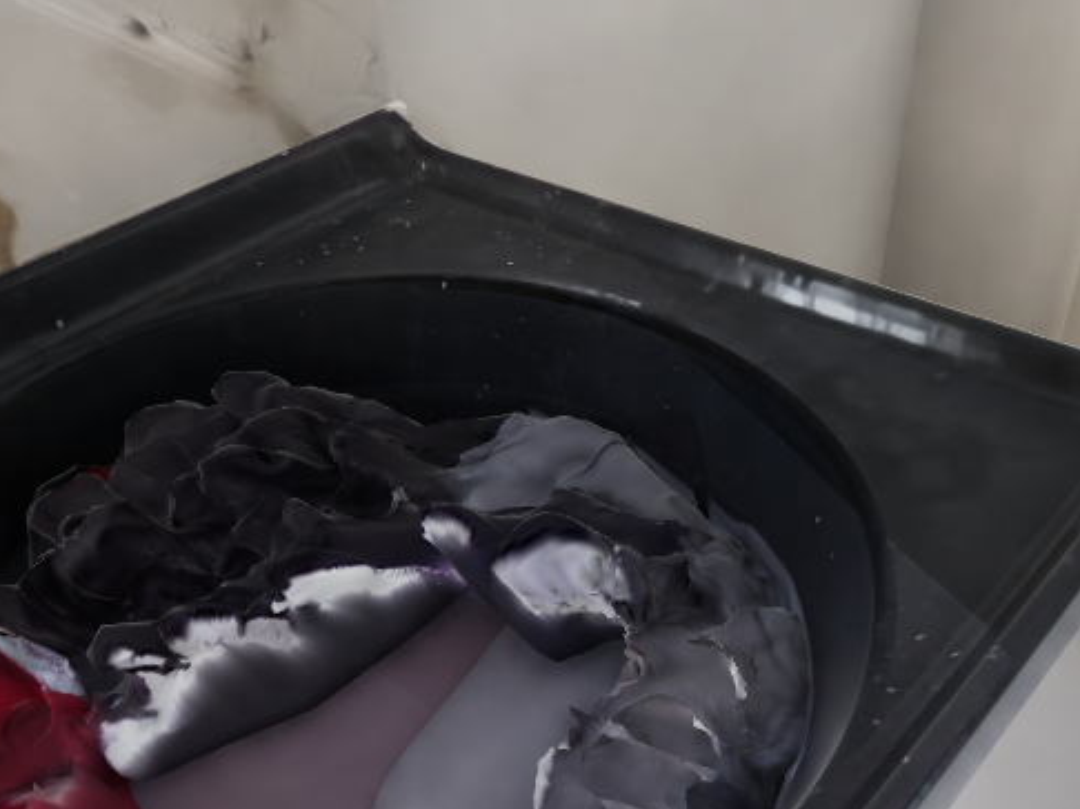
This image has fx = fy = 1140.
Q: How broad is the crumpled dark purple garment at [572, 567], in centimeters? Answer in JSON.
A: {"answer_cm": 12.4}
Q: What's the z-distance of the crumpled dark purple garment at [572, 567] from the camera, in centimeters? Answer in JSON.
A: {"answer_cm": 46.0}
